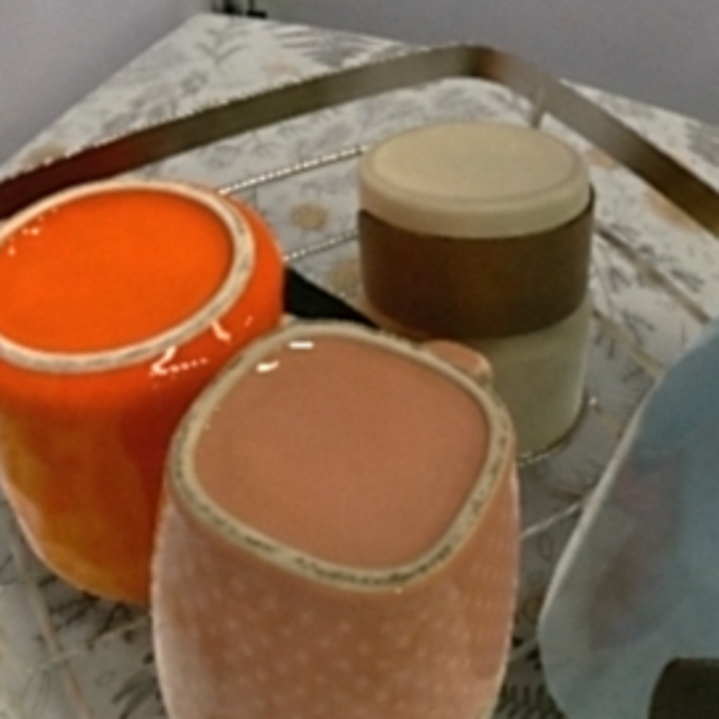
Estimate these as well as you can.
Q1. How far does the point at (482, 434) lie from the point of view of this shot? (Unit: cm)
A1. 12.8 cm, roughly.

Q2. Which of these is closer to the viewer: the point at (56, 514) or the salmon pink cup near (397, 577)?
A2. That's the salmon pink cup near (397, 577).

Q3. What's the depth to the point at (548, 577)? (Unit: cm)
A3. It's roughly 25.7 cm from the lens.

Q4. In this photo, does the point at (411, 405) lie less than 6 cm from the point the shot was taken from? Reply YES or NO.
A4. NO

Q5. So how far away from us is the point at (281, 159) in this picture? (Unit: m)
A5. Estimated at 0.423 m.

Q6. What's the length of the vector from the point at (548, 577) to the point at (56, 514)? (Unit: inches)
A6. 6.2 in or so.

